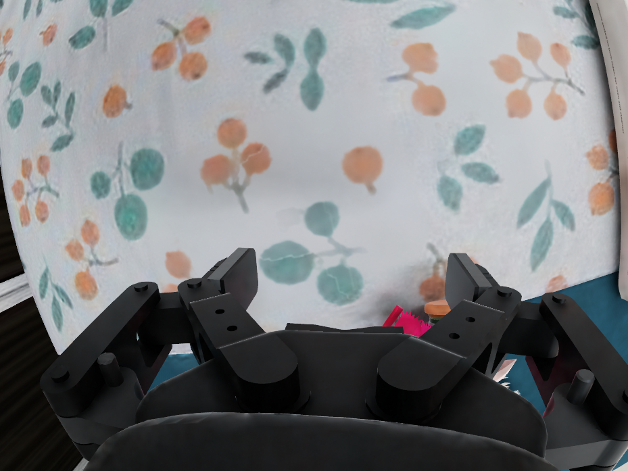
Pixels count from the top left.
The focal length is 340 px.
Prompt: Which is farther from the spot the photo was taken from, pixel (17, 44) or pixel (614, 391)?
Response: pixel (17, 44)

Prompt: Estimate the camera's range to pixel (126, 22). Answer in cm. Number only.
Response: 20.4

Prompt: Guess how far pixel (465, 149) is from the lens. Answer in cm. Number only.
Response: 20.0

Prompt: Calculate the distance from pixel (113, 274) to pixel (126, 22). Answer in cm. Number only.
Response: 20.3

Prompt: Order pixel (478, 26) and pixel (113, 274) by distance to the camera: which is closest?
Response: pixel (478, 26)

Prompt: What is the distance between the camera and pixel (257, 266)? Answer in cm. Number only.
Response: 23.3

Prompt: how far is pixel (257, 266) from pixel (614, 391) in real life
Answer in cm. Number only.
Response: 21.4

